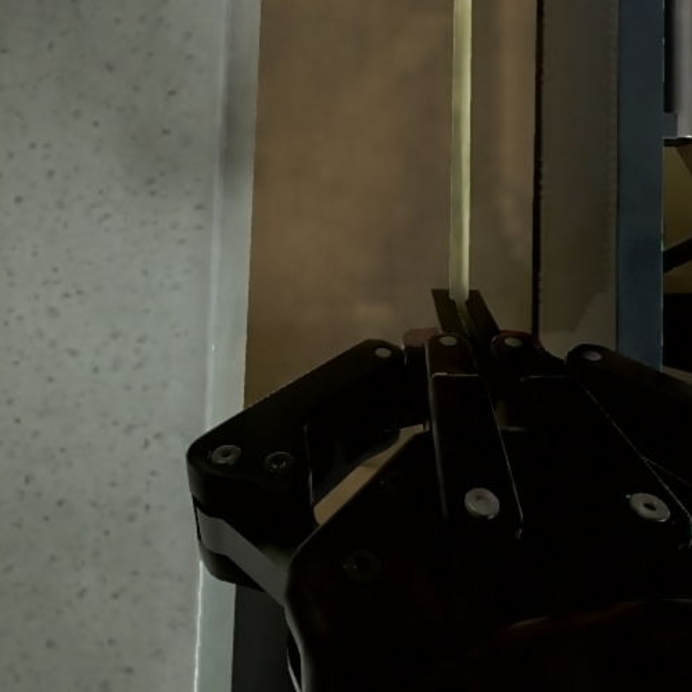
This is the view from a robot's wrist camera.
Operator: Does the surface at (47, 261) appear closer to the camera than the surface at (441, 326) in this picture? Reply YES or NO.
Robot: NO
Operator: Relative to the camera, is the surface at (448, 194) farther off than the stick at pixel (458, 194)? Reply YES or NO.
Robot: YES
Operator: What distance separates the surface at (72, 128) from the camera? Tell me briefly.
Robot: Looks like 17.8 cm.
